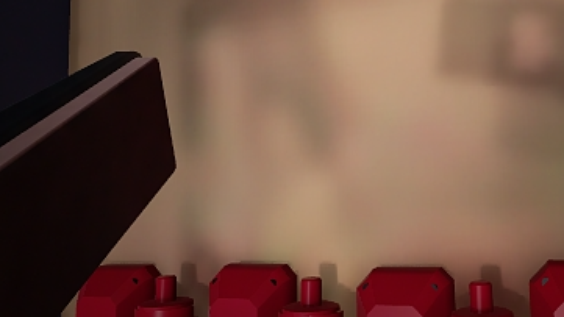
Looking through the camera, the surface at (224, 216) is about 30 centimetres away.
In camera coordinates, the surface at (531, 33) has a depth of 23 centimetres.
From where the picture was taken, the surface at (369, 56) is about 27 centimetres away.
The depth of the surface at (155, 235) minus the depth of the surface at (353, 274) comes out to 5 centimetres.
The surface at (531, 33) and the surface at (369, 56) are 7 centimetres apart.
